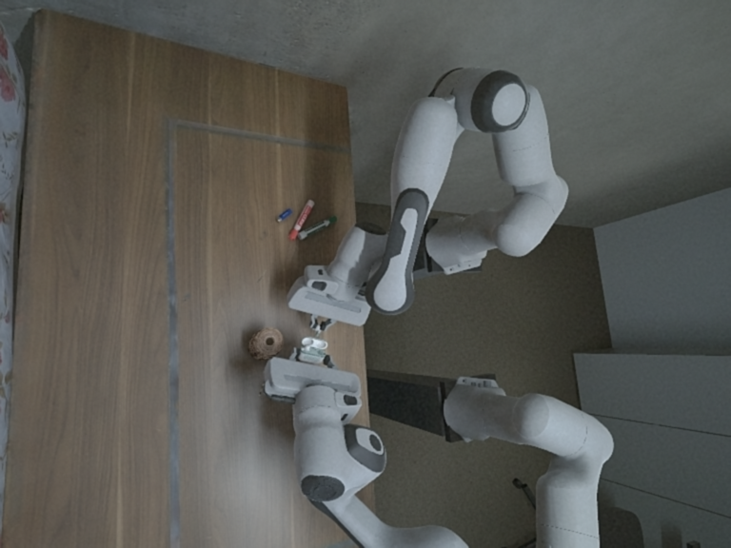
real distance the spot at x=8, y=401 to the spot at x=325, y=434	595 mm.
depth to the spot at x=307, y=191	1056 mm.
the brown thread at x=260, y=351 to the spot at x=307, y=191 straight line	453 mm.
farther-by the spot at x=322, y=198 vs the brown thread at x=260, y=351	221 mm.
